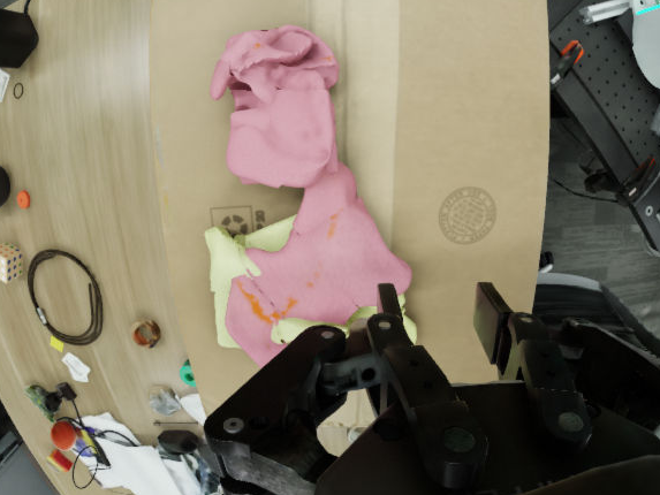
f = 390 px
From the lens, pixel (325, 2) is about 27 centimetres away.
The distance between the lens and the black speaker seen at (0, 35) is 41 centimetres.
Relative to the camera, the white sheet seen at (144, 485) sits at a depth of 77 centimetres.
